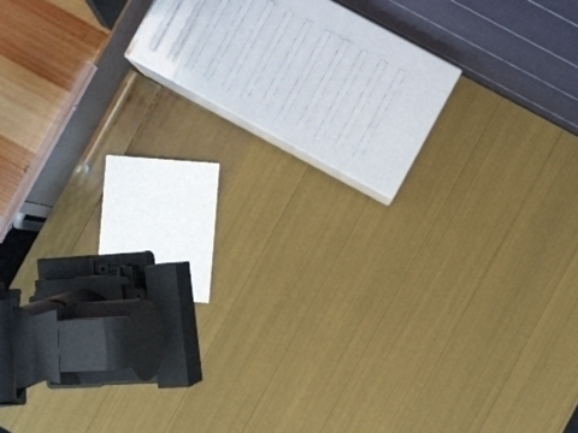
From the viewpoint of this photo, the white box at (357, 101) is 1.2 meters away.
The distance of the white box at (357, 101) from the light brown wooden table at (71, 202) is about 0.3 meters.
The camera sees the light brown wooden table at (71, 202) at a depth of 1.4 meters.
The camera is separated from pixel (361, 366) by 1.3 meters.
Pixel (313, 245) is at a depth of 1.3 meters.
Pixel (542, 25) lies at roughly 1.0 meters from the camera.
